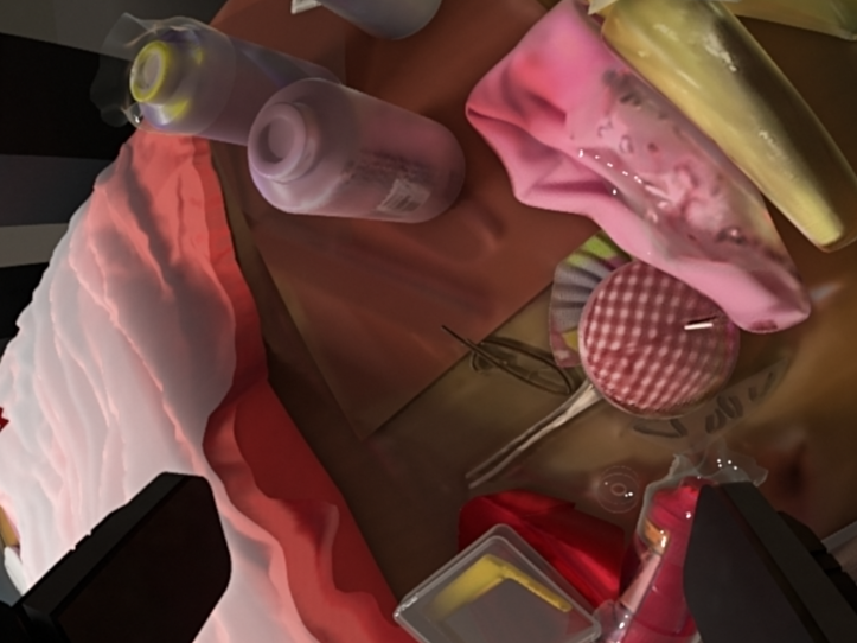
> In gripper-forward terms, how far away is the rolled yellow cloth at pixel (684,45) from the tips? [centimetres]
12.4 centimetres
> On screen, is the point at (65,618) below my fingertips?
Yes
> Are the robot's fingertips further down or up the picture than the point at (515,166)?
Down
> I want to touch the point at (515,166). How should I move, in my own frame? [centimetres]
Right by 1.4 centimetres / up by 6.5 centimetres / forward by 18.5 centimetres
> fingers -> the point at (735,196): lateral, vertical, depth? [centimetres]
Right by 10.2 centimetres / up by 5.4 centimetres / forward by 13.5 centimetres
